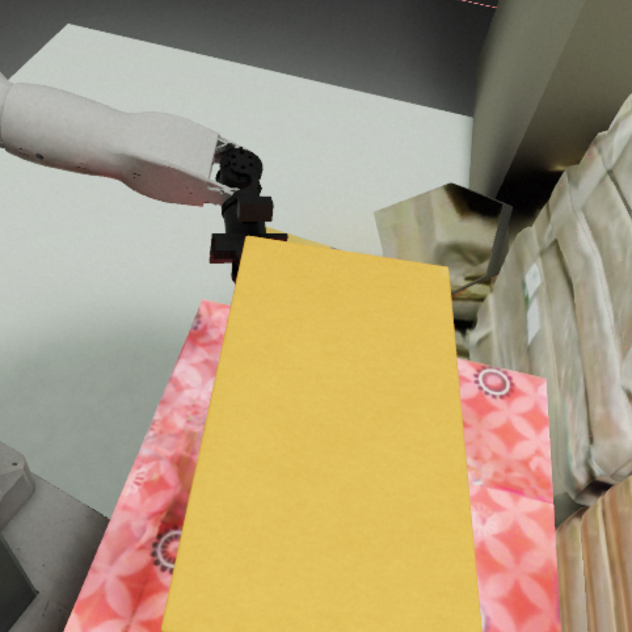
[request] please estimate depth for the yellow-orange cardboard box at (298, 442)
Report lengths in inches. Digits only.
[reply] 21.0
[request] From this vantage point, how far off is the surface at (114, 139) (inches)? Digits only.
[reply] 33.2
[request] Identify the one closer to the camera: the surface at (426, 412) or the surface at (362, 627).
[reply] surface at (362, 627)
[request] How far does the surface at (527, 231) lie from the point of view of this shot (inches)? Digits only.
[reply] 63.8
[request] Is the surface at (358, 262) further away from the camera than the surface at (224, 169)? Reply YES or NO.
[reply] NO.
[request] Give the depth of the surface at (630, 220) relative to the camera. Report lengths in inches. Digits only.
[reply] 44.1
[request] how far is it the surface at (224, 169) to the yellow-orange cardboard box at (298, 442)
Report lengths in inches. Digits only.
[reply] 20.7
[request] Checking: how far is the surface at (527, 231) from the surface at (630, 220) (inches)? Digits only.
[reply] 19.8
